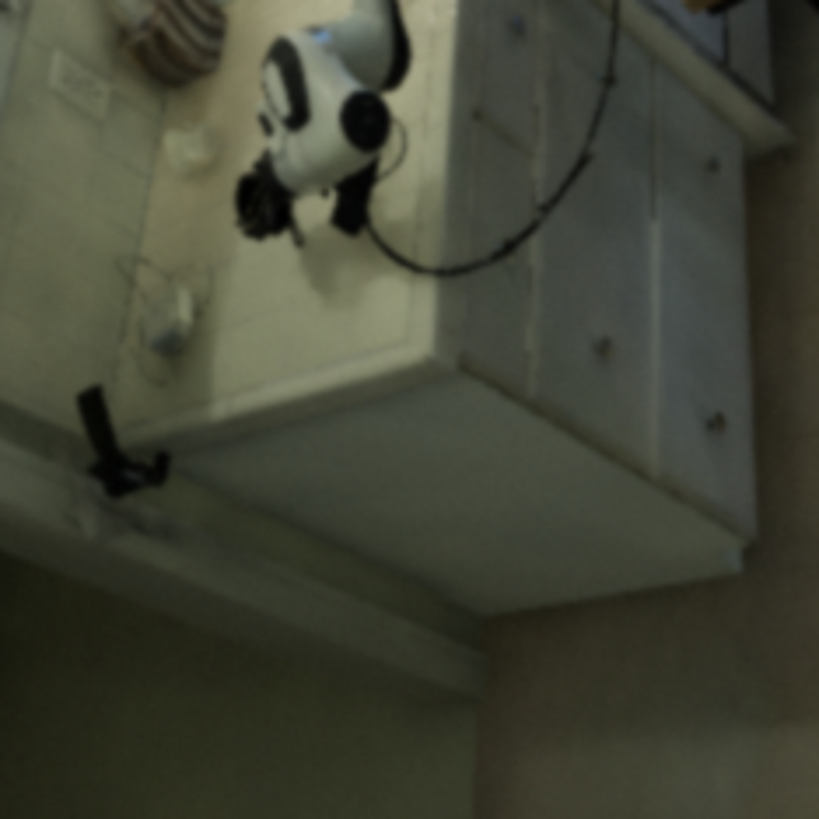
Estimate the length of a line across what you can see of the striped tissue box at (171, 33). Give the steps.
Real size ≈ 14.8 cm
Edges: (140, 11), (216, 66)
Size in pixels = sqrt((216 - 140)^2 + (66 - 11)^2) = 94 px
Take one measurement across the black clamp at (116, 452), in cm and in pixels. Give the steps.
Real size ≈ 14.1 cm
Edges: (80, 416), (150, 486)
Size in pixels = sqrt((150 - 80)^2 + (486 - 416)^2) = 99 px
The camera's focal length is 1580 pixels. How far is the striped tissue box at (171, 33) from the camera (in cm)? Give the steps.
Depth = focal length * real size / size in pixels = 1580 * 14.8 / 94 = 248.8 cm
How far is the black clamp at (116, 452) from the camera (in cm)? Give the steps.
Depth = focal length * real size / size in pixels = 1580 * 14.1 / 99 = 225.0 cm
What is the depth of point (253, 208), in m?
2.00
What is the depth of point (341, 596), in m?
2.57
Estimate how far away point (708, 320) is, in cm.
250.1
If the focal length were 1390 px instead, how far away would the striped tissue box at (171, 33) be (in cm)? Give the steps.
Depth = focal length * real size / size in pixels = 1390 * 14.8 / 94 = 218.9 cm
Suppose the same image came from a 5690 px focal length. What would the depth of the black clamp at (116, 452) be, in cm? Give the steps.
Depth = focal length * real size / size in pixels = 5690 * 14.1 / 99 = 810.4 cm
